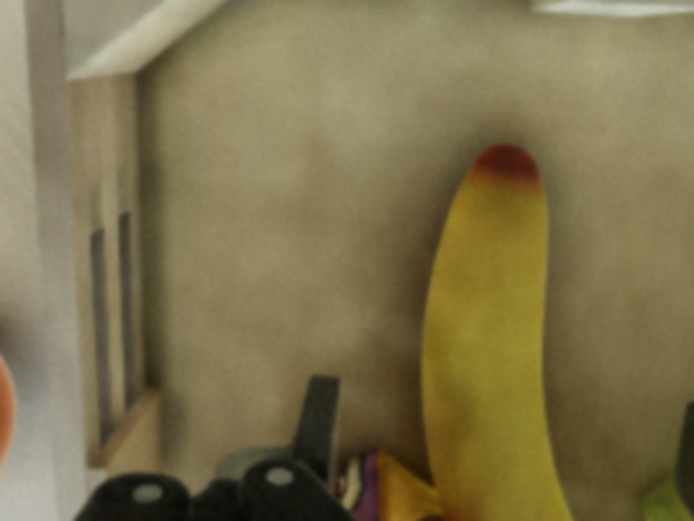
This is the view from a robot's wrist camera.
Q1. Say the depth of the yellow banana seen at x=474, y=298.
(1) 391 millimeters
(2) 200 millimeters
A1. 2

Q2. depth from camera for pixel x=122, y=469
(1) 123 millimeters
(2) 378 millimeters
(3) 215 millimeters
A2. 3

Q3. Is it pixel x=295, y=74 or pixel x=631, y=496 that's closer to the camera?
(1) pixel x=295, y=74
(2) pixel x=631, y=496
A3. 1

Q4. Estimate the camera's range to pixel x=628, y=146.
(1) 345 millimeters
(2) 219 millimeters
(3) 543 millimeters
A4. 2

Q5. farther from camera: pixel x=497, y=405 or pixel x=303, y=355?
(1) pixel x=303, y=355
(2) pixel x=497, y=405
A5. 1

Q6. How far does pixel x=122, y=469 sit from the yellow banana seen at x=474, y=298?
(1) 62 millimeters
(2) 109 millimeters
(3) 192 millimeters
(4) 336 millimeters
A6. 2

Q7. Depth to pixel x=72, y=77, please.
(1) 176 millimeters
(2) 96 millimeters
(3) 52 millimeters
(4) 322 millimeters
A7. 1

